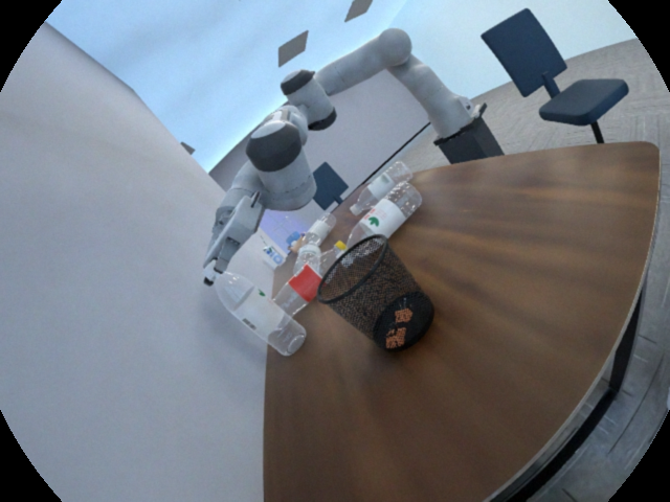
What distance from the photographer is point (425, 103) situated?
67.7 cm

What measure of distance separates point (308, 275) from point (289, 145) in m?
0.261

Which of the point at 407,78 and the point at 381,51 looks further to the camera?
the point at 407,78

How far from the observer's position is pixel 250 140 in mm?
387

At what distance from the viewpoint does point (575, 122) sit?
2.119ft

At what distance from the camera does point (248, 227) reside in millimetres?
355

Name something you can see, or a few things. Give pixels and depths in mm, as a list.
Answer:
- black mesh pen holder [425,324]: 238 mm
- water bottle [393,212]: 470 mm

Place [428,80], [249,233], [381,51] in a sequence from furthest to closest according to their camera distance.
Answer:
[428,80], [381,51], [249,233]

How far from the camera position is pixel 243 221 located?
353 mm

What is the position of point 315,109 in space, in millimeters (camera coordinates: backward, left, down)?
(-676, 57, -420)

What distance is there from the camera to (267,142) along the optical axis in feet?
1.226

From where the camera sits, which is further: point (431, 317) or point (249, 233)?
point (249, 233)

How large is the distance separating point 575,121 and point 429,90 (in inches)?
29.09

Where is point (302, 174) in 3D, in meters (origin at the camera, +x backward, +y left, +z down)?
(-0.439, 0.059, -0.137)

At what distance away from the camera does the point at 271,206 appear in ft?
1.636

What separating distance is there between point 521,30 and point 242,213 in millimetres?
1639

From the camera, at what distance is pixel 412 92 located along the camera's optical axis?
67.9 centimetres

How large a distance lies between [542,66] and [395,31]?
3.555 ft
